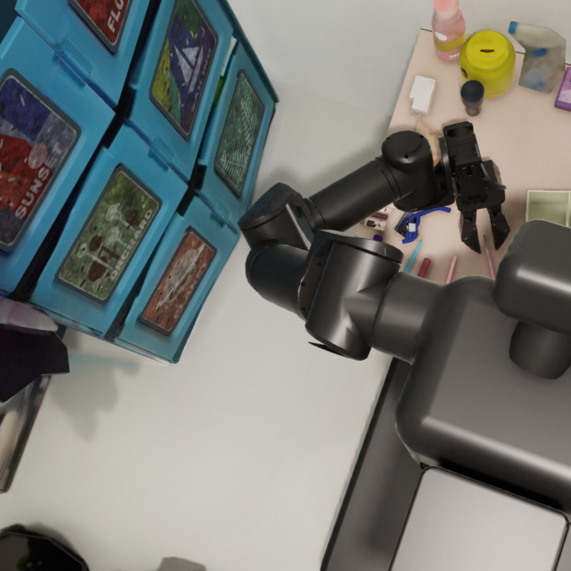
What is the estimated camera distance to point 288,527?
2300mm

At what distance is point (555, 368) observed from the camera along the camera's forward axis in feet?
3.33

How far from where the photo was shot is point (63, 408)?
248.5 cm

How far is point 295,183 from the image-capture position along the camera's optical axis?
2.48 metres

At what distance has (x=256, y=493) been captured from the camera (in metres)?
2.33

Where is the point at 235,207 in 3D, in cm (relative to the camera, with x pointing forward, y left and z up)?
(234.2, 12.1, 19.0)

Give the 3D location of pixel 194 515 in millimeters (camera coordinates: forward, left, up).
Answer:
(2353, 222, -562)

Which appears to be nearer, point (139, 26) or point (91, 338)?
point (139, 26)

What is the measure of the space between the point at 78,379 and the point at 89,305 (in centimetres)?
66.0

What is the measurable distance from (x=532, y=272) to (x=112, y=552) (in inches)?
67.40

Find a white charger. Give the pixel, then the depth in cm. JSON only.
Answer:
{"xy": [422, 97], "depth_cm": 180.3}

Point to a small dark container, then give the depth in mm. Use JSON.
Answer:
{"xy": [474, 98], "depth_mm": 1711}

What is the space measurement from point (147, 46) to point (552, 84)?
73.4 centimetres

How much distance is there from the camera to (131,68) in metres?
1.69

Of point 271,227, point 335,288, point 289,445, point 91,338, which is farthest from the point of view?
point 91,338

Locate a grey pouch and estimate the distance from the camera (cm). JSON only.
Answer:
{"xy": [548, 57], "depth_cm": 168.9}

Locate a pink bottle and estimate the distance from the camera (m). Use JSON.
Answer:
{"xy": [444, 29], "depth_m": 1.706}

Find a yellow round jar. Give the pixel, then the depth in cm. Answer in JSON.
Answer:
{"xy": [485, 49], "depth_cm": 170.1}

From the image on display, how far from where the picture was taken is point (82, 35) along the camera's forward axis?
1477 mm

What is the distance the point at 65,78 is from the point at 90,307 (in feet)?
1.81

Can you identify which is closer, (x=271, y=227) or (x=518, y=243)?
(x=518, y=243)

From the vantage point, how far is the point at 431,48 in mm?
1842
